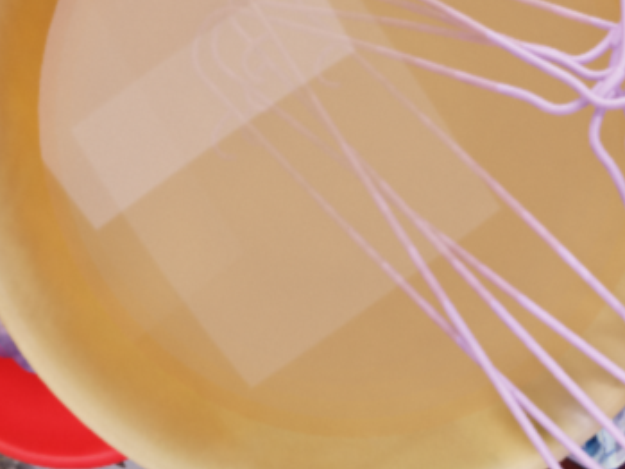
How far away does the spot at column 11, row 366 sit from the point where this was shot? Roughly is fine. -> about 60 centimeters
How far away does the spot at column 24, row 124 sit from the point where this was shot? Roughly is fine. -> about 22 centimeters
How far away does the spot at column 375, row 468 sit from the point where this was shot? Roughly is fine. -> about 26 centimeters
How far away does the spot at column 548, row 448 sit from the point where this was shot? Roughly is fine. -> about 26 centimeters
